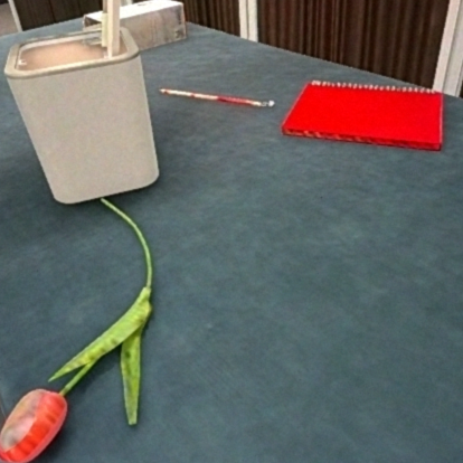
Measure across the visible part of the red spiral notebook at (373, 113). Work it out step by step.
Actual size ≈ 20.5 cm
Edges: (293, 106), (441, 120)
Size in the image = √((441 - 293)² + (120 - 106)²) = 149 px
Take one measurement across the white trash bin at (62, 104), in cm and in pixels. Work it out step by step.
Actual size ≈ 13.1 cm
Edges: (14, 97), (141, 67)
Size in the image = √((141 - 14)² + (97 - 67)²) = 130 px
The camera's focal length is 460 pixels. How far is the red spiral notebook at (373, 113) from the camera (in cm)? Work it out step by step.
Distance = focal length × actual size / size in the image = 460 × 20.5 / 149 = 63.3 cm
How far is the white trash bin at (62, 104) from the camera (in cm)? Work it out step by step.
Distance = focal length × actual size / size in the image = 460 × 13.1 / 130 = 46.4 cm
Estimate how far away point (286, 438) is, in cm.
29.6
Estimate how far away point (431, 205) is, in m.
0.486
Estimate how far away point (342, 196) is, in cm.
51.1
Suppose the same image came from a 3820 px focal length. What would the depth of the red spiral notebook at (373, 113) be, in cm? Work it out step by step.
Distance = focal length × actual size / size in the image = 3820 × 20.5 / 149 = 525.6 cm
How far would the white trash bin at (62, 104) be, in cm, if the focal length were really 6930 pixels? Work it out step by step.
Distance = focal length × actual size / size in the image = 6930 × 13.1 / 130 = 698.3 cm
